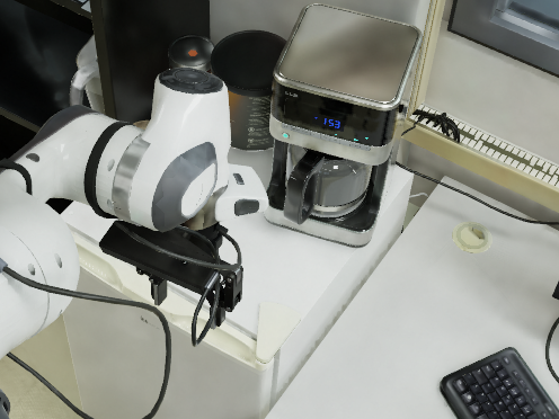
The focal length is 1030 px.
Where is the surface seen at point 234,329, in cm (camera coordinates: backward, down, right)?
(-172.5, 20.2, -7.5)

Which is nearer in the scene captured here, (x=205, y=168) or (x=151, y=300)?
(x=205, y=168)

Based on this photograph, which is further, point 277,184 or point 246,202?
point 277,184

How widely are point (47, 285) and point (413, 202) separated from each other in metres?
1.584

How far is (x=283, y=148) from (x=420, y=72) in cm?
33.6

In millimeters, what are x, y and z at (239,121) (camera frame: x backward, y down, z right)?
(-1905, -164, -74)

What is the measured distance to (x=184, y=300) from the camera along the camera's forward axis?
1.755m

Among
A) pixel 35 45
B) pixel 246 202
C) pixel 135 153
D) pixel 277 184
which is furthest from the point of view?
pixel 35 45

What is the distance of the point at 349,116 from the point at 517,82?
45.5cm

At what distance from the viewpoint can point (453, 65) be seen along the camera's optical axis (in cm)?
195.5

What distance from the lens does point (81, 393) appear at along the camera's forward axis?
2.278 m

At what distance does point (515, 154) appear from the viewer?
1980 mm

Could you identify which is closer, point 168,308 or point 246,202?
point 246,202

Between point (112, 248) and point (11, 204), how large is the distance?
280 millimetres

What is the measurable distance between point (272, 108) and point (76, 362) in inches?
32.46

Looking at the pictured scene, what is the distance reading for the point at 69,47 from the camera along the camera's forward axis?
229.1cm

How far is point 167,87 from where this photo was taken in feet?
3.456

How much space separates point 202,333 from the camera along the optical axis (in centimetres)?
114.6

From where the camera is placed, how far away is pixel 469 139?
2001 millimetres

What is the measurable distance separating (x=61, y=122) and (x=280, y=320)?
2.515 ft

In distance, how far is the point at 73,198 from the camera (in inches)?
41.80

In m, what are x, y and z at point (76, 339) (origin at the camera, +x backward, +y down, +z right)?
(-2.075, 0.265, -0.414)

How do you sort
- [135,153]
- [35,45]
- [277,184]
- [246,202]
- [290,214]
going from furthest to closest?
[35,45] > [277,184] > [290,214] > [246,202] > [135,153]
